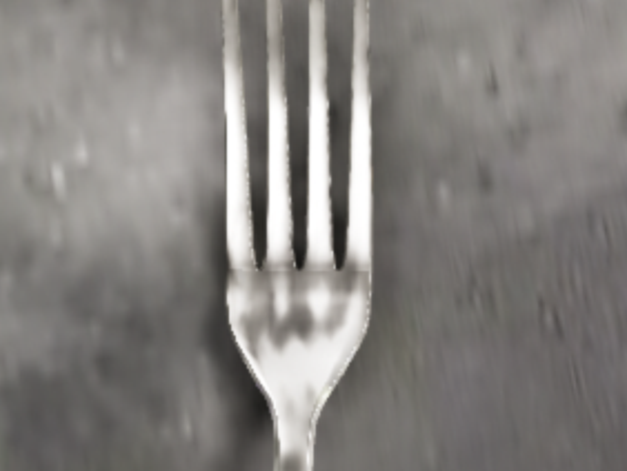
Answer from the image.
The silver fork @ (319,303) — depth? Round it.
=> 8cm.
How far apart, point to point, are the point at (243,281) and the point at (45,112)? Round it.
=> 5cm.
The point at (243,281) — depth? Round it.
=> 8cm.
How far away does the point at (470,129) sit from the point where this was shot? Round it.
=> 8cm.
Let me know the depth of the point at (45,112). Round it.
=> 9cm.
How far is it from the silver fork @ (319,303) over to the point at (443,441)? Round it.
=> 3cm.
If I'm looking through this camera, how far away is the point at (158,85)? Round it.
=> 9cm.
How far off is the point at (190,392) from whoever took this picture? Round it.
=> 8cm.
